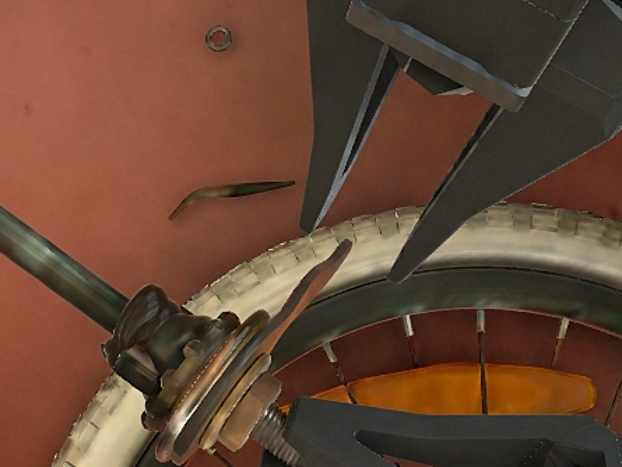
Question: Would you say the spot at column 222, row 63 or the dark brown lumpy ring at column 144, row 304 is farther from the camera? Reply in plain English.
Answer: Comparing the dark brown lumpy ring at column 144, row 304 and the spot at column 222, row 63, the more distant object is the spot at column 222, row 63.

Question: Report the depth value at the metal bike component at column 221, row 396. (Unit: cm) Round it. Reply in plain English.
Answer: The camera sees the metal bike component at column 221, row 396 at a depth of 23 centimeters.

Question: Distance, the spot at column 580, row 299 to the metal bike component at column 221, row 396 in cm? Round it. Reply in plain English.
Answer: The Euclidean distance from the spot at column 580, row 299 to the metal bike component at column 221, row 396 measures 24 centimeters.

